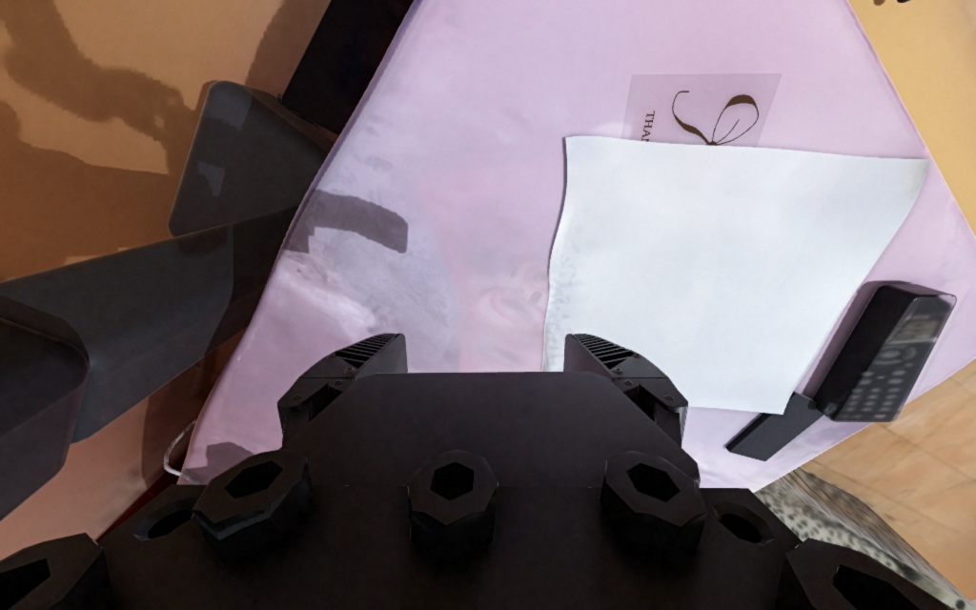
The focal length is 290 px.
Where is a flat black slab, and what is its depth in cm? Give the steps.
Location: (757, 440)
Edges: (741, 455), (812, 399)
Apparent size = sqrt((812 - 741)^2 + (455 - 399)^2) = 90 px
True size ≈ 12.9 cm
Depth = focal length * true size / apparent size = 290 * 12.9 / 90 = 41.6 cm
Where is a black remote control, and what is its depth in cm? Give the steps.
Location: (886, 355)
Edges: (847, 422), (919, 285)
Apparent size = sqrt((919 - 847)^2 + (422 - 285)^2) = 155 px
True size ≈ 19.2 cm
Depth = focal length * true size / apparent size = 290 * 19.2 / 155 = 35.9 cm
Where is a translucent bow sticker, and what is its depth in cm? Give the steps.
Location: (716, 119)
Edges: (626, 104), (768, 110)
Apparent size = sqrt((768 - 626)^2 + (110 - 104)^2) = 142 px
True size ≈ 12.9 cm
Depth = focal length * true size / apparent size = 290 * 12.9 / 142 = 26.3 cm
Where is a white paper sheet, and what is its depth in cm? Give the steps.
Location: (675, 267)
Edges: (550, 261), (858, 287)
Apparent size = sqrt((858 - 550)^2 + (287 - 261)^2) = 309 px
True size ≈ 35.9 cm
Depth = focal length * true size / apparent size = 290 * 35.9 / 309 = 33.7 cm
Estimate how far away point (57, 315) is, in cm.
30.9
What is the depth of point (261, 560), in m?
0.016
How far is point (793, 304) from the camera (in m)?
0.352
